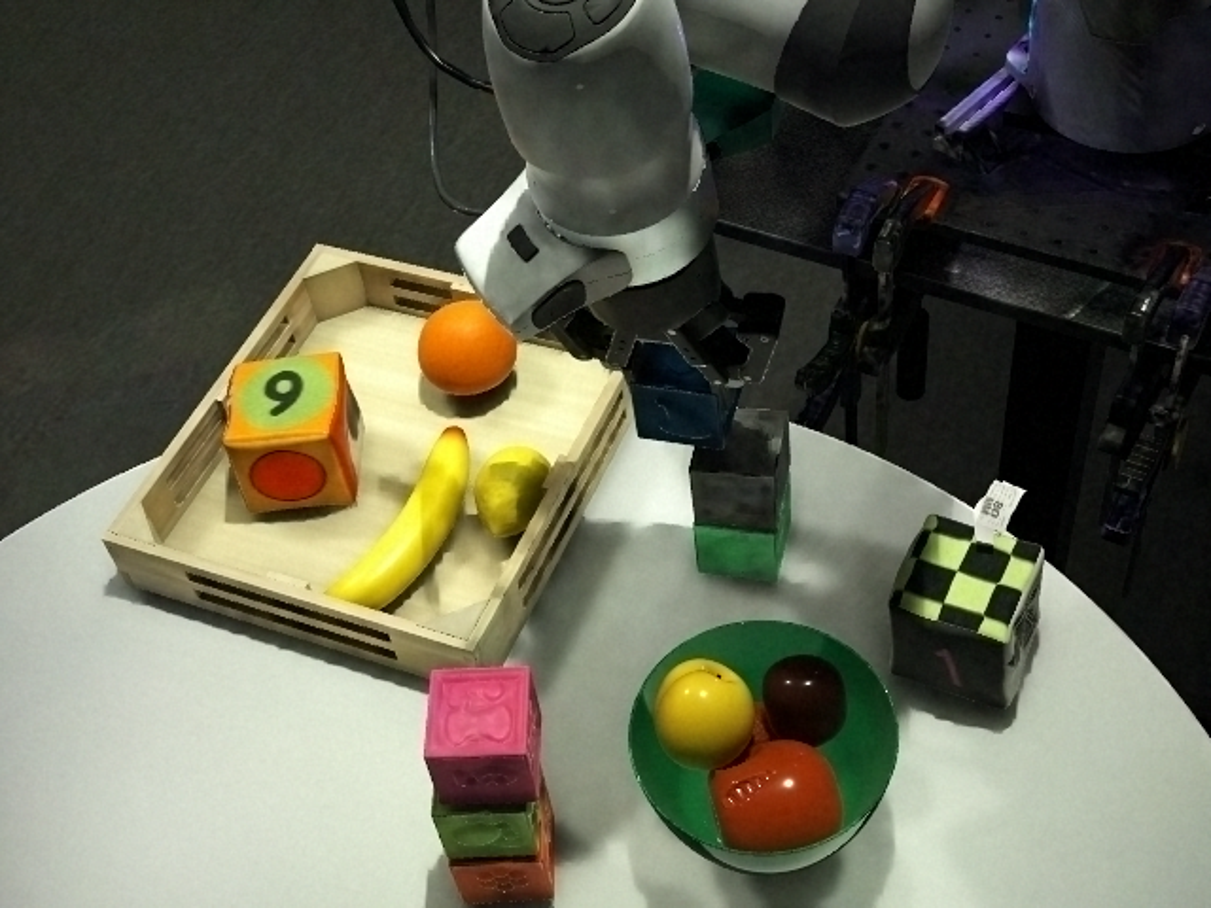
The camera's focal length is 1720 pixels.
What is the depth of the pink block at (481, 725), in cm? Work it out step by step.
Physical size ~ 7.5 cm
Edge pixels: (480, 668), (484, 803)
Apparent size = sqrt((484 - 480)**2 + (803 - 668)**2) = 135 px
Depth = focal length * physical size / apparent size = 1720 * 7.5 / 135 = 95.6 cm
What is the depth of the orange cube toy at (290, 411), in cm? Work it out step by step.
Physical size ~ 10.5 cm
Edge pixels: (286, 357), (299, 506)
Apparent size = sqrt((299 - 286)**2 + (506 - 357)**2) = 150 px
Depth = focal length * physical size / apparent size = 1720 * 10.5 / 150 = 120.4 cm
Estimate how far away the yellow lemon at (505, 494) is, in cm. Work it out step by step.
Physical size ~ 6.3 cm
Edge pixels: (488, 529), (529, 446)
Apparent size = sqrt((529 - 488)**2 + (529 - 446)**2) = 93 px
Depth = focal length * physical size / apparent size = 1720 * 6.3 / 93 = 116.5 cm
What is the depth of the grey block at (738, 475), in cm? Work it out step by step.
Physical size ~ 7.5 cm
Edge pixels: (733, 525), (745, 408)
Apparent size = sqrt((745 - 733)**2 + (525 - 408)**2) = 118 px
Depth = focal length * physical size / apparent size = 1720 * 7.5 / 118 = 109.3 cm
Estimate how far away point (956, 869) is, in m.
0.995
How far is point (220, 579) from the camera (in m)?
1.133
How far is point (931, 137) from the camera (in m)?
1.312
